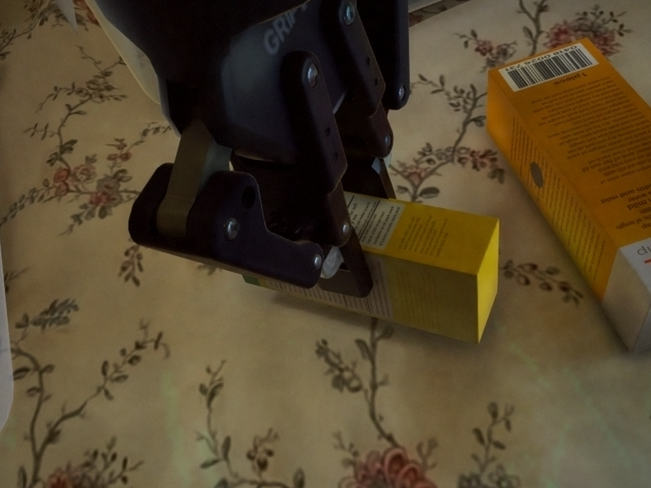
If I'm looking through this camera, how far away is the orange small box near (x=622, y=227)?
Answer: Approximately 10.1 inches.
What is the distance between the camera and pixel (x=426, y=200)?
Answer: Depth: 13.1 inches.
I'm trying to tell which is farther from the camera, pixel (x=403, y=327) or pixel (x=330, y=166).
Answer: Pixel (x=403, y=327) lies farther out.
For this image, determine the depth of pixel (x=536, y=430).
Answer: 10.2 inches from the camera.
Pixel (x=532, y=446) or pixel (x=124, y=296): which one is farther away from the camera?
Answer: Farther: pixel (x=124, y=296)
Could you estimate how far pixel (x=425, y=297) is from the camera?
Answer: About 9.8 inches from the camera.
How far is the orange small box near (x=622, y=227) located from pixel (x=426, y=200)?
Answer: I'd say 3.9 inches.
